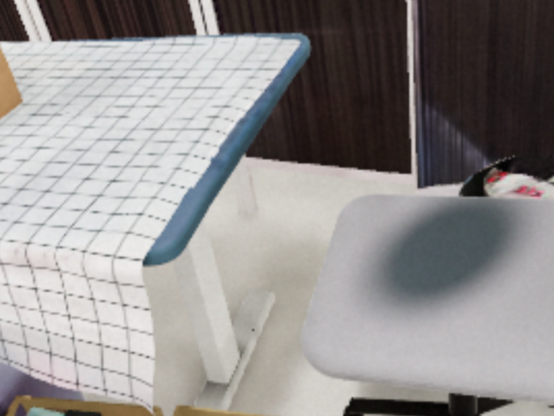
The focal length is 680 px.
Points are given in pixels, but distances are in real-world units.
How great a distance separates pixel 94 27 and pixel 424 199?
3.513ft

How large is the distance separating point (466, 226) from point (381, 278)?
192 millimetres

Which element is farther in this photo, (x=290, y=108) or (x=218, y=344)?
(x=290, y=108)

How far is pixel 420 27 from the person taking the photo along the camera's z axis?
4.871 feet

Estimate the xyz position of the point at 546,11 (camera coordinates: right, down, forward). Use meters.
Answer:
(0.568, -0.414, 1.436)

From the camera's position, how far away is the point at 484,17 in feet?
4.793

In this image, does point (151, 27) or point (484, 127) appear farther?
point (151, 27)

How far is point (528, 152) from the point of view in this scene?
1640 millimetres

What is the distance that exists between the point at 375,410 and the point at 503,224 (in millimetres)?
452

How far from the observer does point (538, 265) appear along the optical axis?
1.085m

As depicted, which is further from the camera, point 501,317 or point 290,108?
point 290,108

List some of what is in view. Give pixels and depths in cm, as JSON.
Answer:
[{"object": "office chair", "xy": [521, 272], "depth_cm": 107.9}]

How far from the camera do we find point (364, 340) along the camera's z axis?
1013mm

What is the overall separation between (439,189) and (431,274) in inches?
25.65

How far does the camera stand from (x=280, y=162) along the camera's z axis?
6.365ft

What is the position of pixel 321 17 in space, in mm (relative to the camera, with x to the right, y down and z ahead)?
(106, -454, 1619)

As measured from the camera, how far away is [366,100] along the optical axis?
1705 mm

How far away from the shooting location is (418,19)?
1.474 m
